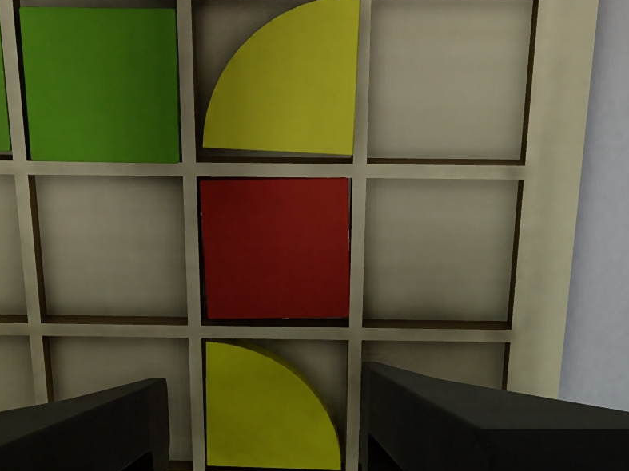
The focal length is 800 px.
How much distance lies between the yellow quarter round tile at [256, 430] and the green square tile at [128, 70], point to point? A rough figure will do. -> Roughly 7 centimeters.
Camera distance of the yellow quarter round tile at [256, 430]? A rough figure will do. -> About 14 centimeters from the camera.
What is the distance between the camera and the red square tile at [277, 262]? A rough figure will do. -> It's 13 centimeters away.
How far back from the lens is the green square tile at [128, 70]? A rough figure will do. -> Somewhere near 13 centimeters.
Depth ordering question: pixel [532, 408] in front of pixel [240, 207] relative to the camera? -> Yes
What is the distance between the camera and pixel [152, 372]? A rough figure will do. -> Estimated at 14 centimeters.
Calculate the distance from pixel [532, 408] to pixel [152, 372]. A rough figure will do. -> Straight line: 9 centimeters.
